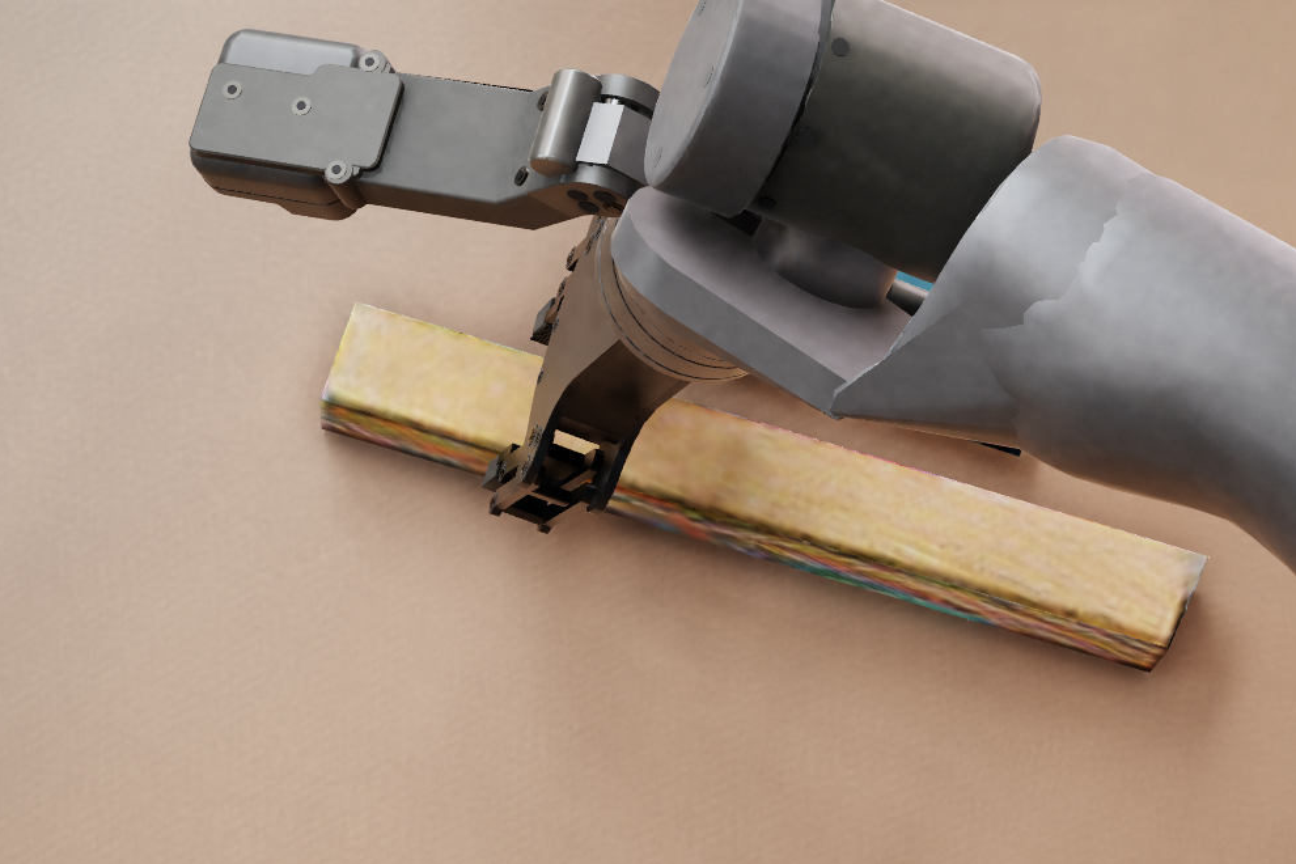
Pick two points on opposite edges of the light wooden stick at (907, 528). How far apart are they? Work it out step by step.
Physical size: about 4.1 cm
Edge pixels: (888, 595), (925, 471)
Apparent size = sqrt((925 - 888)^2 + (595 - 471)^2) = 129 px
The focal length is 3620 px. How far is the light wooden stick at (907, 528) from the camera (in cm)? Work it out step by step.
Distance from the camera = focal length * physical size / apparent size = 3620 * 4.1 / 129 = 115.1 cm
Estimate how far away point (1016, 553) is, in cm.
107.6
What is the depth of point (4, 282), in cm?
109.8
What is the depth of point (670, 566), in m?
1.094
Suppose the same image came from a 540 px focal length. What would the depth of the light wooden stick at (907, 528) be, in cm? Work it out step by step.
Distance from the camera = focal length * physical size / apparent size = 540 * 4.1 / 129 = 17.2 cm
